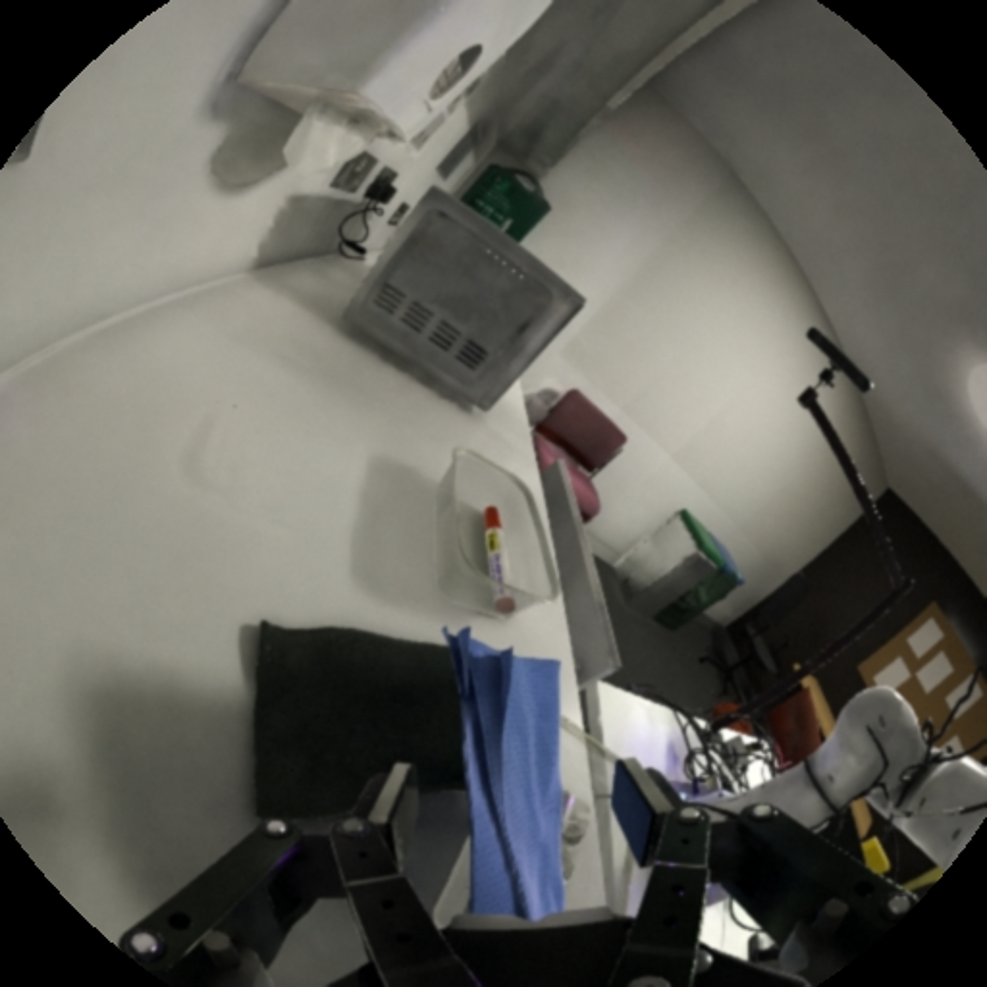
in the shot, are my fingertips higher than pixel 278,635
nope
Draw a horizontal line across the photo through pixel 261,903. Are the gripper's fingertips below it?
nope
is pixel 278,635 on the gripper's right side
nope
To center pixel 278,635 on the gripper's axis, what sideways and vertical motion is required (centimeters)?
13.4 centimeters to the left; 2.7 centimeters up
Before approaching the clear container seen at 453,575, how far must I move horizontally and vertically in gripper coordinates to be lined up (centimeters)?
3.9 centimeters to the left; 6.1 centimeters up
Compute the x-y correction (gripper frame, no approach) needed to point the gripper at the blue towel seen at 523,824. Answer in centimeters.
0.7 centimeters to the right; 5.3 centimeters down
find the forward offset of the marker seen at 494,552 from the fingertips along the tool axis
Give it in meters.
approximately 0.273 meters
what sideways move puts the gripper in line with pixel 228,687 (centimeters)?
15.0 centimeters to the left
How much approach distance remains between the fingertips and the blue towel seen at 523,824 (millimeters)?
approximately 38 millimeters
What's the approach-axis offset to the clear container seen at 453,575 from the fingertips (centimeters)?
approximately 19.3 centimeters
